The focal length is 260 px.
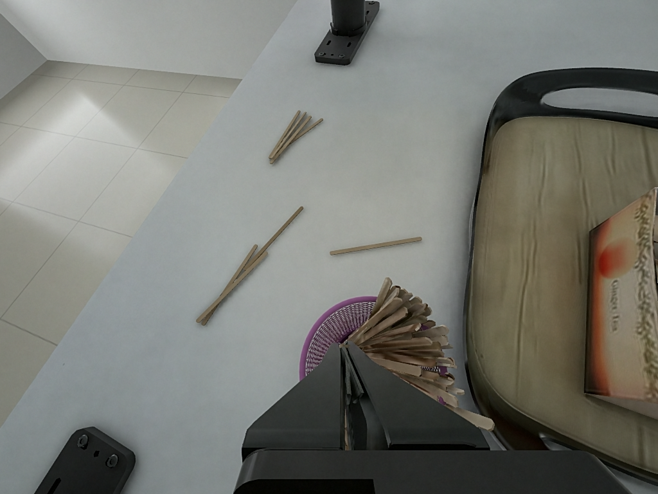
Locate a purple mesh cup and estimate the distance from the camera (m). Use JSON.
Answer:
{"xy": [355, 300], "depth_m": 0.178}

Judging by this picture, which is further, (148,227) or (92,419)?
(148,227)

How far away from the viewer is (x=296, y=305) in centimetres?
28.5

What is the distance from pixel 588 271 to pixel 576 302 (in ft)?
0.124

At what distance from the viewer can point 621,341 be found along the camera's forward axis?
200 mm

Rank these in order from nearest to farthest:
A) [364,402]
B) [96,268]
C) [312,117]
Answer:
[364,402] → [312,117] → [96,268]

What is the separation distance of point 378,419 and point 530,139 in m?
0.418

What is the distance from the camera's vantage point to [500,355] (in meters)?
0.237

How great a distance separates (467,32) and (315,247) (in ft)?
1.618

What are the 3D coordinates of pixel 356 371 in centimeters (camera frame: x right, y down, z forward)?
(1.0, 4.4, 9.1)

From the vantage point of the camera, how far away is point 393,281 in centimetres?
28.4

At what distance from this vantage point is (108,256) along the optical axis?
140.8 cm

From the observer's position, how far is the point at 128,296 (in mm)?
314

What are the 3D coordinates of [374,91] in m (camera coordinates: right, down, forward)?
(0.075, -0.255, 0.423)

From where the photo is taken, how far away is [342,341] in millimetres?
259

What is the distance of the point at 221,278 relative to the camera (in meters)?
0.310

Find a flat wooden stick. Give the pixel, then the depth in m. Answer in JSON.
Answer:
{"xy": [404, 368], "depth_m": 0.170}

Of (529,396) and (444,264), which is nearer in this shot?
(529,396)

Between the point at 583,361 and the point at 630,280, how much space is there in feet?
0.261
